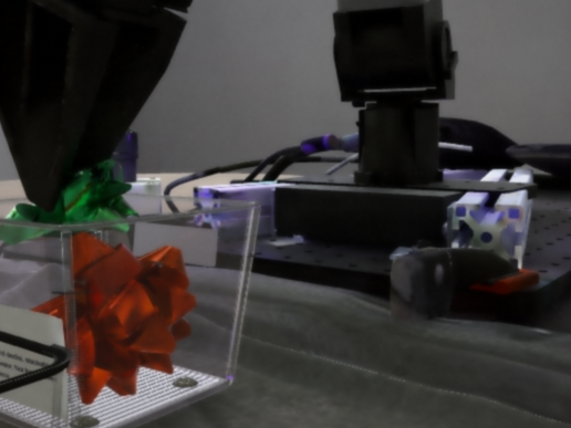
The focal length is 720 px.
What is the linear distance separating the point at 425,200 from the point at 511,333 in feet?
0.568

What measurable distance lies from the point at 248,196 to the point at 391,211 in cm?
12.0

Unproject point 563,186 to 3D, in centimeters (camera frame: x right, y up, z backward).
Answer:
(39.9, 4.0, -105.7)

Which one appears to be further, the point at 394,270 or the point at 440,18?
the point at 440,18

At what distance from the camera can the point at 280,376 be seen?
31.4cm

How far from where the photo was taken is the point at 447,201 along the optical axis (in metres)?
0.493

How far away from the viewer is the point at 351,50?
1.742ft

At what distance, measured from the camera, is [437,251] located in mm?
358

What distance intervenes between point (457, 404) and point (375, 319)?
0.080 m

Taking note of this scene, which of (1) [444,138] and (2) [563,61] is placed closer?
(1) [444,138]

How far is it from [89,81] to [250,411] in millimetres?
138

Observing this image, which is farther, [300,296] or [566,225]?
[566,225]

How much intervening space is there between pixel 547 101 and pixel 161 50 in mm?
1916

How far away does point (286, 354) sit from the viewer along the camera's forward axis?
326 mm

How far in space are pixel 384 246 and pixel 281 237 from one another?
9.4cm

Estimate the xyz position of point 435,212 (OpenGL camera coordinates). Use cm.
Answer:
(10.1, 0.1, -49.1)

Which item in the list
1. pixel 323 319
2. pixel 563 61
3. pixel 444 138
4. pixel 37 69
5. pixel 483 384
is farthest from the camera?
pixel 563 61

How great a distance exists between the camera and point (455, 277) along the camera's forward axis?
1.207ft

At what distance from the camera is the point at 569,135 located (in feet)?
6.544

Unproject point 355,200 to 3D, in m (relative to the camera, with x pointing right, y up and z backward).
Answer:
(0.051, 0.010, -0.526)

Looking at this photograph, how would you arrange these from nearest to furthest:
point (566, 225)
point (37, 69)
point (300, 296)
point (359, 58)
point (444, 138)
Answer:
1. point (37, 69)
2. point (300, 296)
3. point (359, 58)
4. point (566, 225)
5. point (444, 138)

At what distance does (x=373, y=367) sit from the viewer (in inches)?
12.58

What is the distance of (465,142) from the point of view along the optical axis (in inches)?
28.53
